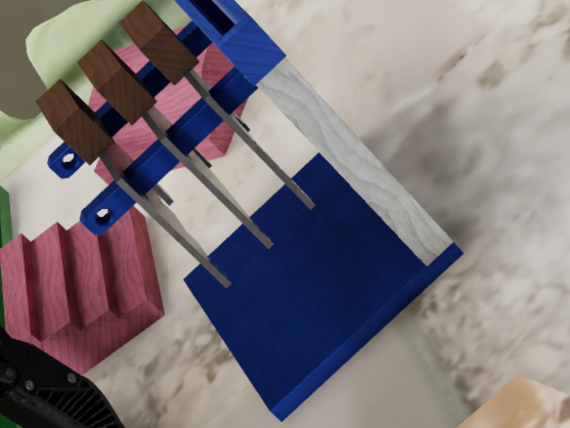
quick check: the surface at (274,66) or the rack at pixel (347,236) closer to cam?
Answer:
surface at (274,66)
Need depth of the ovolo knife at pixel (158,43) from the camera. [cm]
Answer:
75.1
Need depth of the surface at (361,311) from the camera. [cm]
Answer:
79.6
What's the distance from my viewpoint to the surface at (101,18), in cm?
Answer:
190.7
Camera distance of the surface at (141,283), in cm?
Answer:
91.1
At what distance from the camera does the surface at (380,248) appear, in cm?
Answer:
81.7
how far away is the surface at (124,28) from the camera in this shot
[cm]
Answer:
77.1
